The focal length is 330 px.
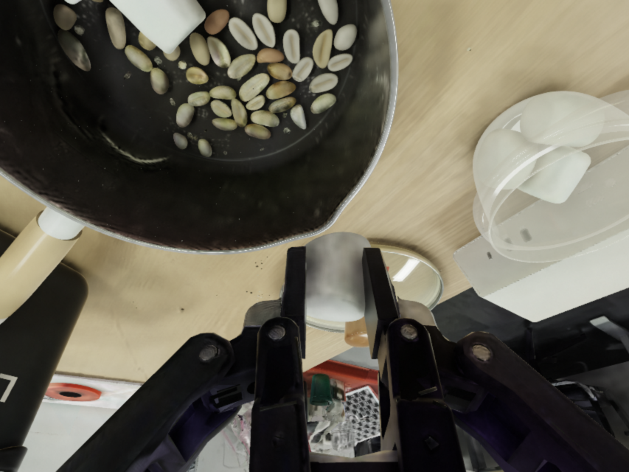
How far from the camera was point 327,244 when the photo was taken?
132 millimetres

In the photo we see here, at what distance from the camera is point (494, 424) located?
94 mm

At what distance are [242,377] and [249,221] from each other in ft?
0.361

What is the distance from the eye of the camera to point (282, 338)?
92mm

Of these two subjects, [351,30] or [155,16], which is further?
[351,30]

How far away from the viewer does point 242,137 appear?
0.689ft

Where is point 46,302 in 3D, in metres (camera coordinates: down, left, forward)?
(0.058, 0.232, 0.286)

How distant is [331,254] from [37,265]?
0.171 m

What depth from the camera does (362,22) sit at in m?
0.158

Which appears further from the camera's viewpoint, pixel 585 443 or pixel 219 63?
pixel 219 63

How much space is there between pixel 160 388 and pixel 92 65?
0.181 metres

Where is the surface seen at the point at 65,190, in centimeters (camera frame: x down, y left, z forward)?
(-2.2, 11.9, 15.7)

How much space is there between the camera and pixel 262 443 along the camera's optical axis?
0.217 feet

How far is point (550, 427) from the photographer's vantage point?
72mm

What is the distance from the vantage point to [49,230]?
0.556 feet

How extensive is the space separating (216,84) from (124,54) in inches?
1.86

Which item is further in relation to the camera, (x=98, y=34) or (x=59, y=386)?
(x=59, y=386)
